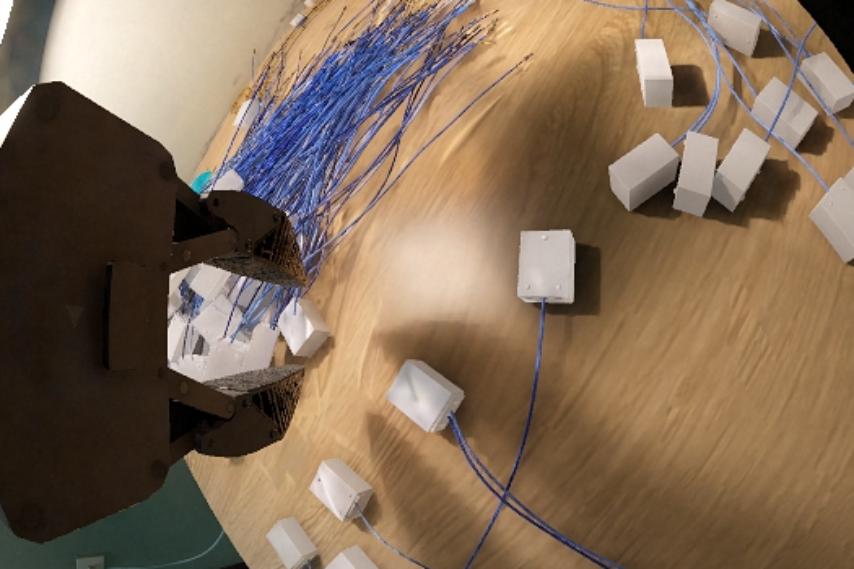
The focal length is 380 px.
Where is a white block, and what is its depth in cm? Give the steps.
Location: (313, 334)
Opposite edges: (284, 339), (320, 316)
Size in the image = sqrt((320 - 284)^2 + (339 - 316)^2) = 43 px
Physical size: about 2.9 cm
Distance from the camera = focal length * physical size / size in the image = 380 * 2.9 / 43 = 25.6 cm
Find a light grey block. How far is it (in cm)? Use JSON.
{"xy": [701, 179], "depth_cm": 13.6}
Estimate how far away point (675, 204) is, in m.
0.16
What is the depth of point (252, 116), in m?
0.36
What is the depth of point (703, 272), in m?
0.15
